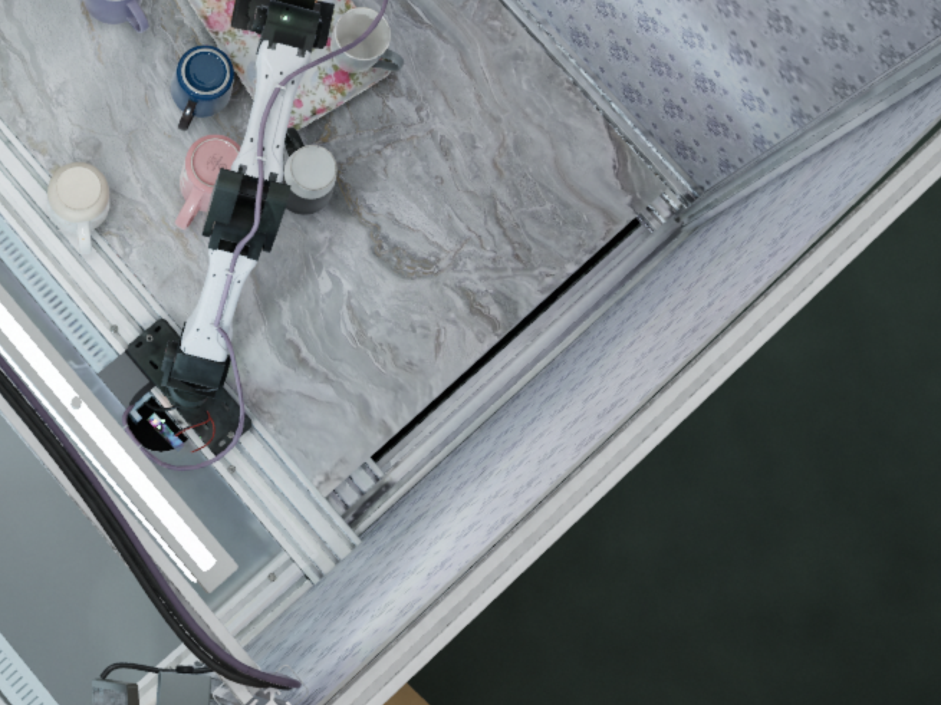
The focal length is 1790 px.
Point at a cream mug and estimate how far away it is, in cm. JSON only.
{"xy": [71, 201], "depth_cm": 247.9}
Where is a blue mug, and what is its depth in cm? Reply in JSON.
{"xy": [198, 81], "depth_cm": 255.7}
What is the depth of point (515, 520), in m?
1.612
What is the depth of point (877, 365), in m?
3.445
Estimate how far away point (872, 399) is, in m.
3.425
